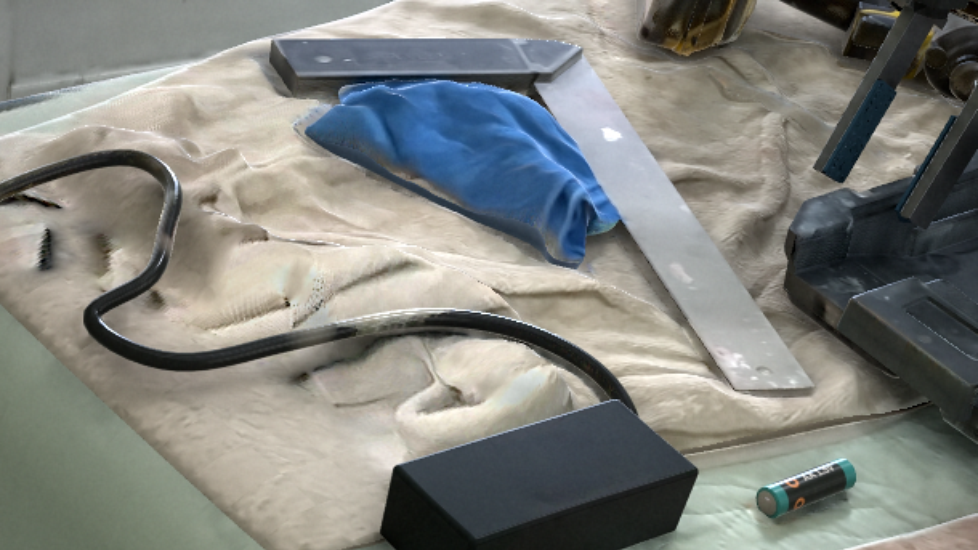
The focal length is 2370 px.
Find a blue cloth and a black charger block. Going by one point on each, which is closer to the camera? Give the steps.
Blue cloth: at (513, 170), depth ~ 117.2 cm
Black charger block: at (547, 480), depth ~ 95.1 cm
Compare the depths: 95.1 < 117.2
Answer: black charger block
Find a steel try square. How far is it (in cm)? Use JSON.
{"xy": [608, 129], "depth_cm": 126.4}
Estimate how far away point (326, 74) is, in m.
1.26
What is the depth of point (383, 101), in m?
1.21
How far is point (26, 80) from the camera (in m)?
2.58
